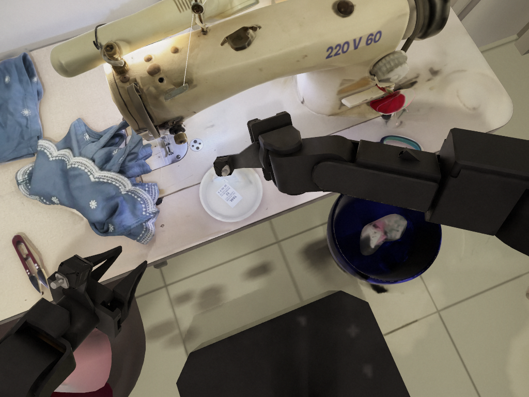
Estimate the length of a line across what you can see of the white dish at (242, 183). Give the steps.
True span ≈ 10.9 cm
Edges: (199, 193), (262, 195)
Span in pixels = √((262 − 199)² + (195 − 193)²) = 63 px
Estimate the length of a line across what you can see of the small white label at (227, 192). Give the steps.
True span ≈ 4.0 cm
Edges: (221, 187), (237, 202)
Span in pixels = √((237 − 221)² + (202 − 187)²) = 22 px
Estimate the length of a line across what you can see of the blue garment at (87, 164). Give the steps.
True span ≈ 24.6 cm
Edges: (39, 139), (156, 201)
Span in pixels = √((156 − 39)² + (201 − 139)²) = 132 px
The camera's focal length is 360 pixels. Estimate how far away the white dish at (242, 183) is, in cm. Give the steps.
Depth = focal length × true span ÷ span in pixels = 360 × 10.9 ÷ 63 = 62.3 cm
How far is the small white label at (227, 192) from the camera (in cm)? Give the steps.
Depth = focal length × true span ÷ span in pixels = 360 × 4.0 ÷ 22 = 65.5 cm
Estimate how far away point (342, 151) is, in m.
0.461
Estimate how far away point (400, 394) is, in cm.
101.6
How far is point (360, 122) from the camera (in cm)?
68.0
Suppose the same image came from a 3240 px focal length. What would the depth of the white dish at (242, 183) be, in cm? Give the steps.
Depth = focal length × true span ÷ span in pixels = 3240 × 10.9 ÷ 63 = 560.6 cm
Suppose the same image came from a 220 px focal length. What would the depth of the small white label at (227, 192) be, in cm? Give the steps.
Depth = focal length × true span ÷ span in pixels = 220 × 4.0 ÷ 22 = 40.0 cm
